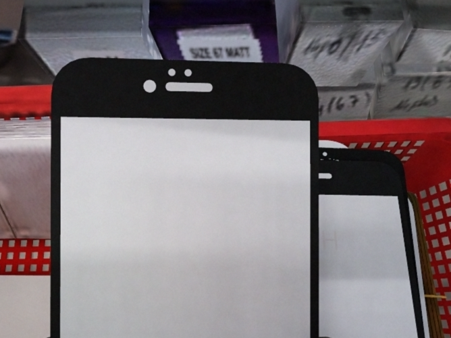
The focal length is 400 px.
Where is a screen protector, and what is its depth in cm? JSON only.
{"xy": [140, 220], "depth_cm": 10.4}
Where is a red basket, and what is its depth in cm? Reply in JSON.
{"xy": [19, 100], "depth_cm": 20.1}
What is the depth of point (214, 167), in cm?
10.6
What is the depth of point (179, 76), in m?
0.105
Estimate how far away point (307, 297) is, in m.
0.108
